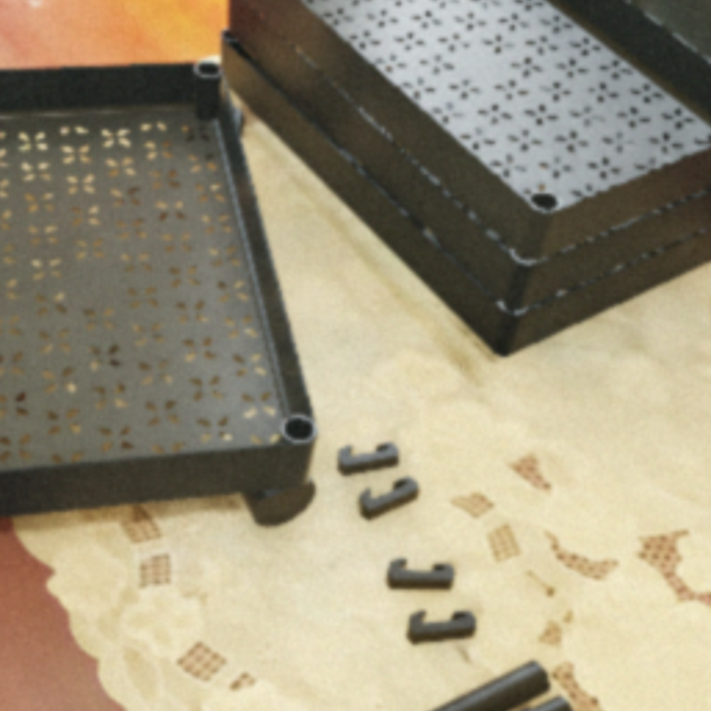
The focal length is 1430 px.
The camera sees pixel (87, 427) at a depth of 72.1 cm.
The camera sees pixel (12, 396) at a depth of 72.9 cm.
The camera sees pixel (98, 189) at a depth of 84.9 cm.
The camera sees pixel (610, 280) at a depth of 84.4 cm.
